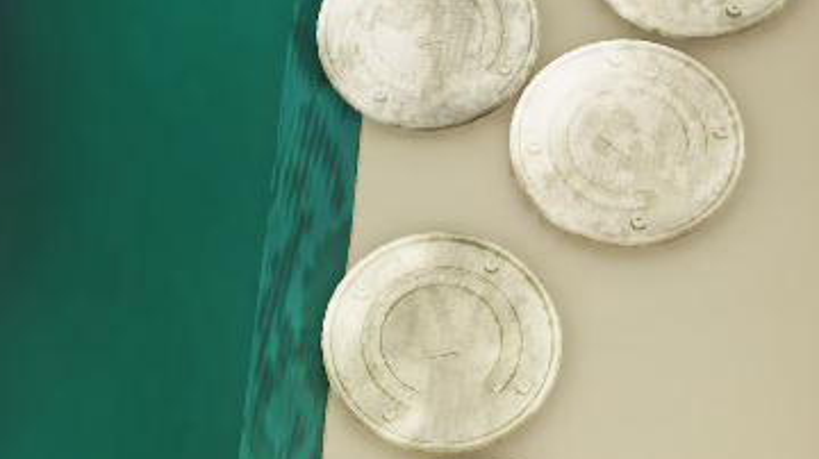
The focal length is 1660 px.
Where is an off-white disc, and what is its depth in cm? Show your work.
Position in the image: (401, 62)
Edge pixels: (316, 34), (539, 34)
Span in the image = 539 - 316 = 223 px
Physical span ≈ 11.4 cm
Depth = focal length · physical span / span in the image = 1660 · 11.4 / 223 = 84.9 cm
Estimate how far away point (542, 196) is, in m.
0.83
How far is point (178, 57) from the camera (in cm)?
89.8
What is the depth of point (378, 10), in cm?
87.5
